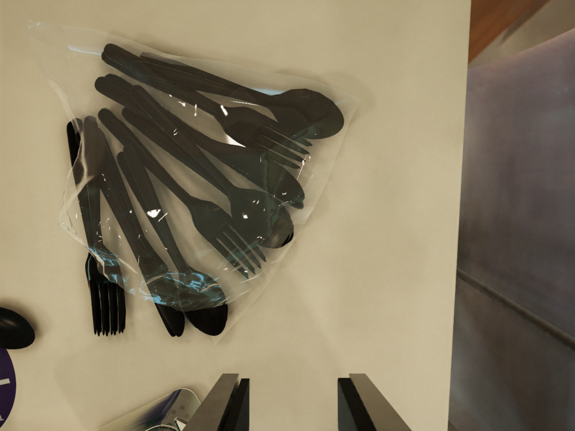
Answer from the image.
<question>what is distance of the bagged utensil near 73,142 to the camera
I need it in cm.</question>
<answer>28.1 centimeters</answer>
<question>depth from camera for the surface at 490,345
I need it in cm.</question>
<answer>77.3 centimeters</answer>
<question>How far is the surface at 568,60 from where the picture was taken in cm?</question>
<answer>56.2 centimeters</answer>
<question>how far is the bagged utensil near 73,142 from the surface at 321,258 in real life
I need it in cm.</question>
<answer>19.3 centimeters</answer>
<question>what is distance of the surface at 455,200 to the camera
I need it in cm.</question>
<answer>30.1 centimeters</answer>
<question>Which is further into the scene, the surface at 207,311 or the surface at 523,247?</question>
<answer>The surface at 523,247</answer>
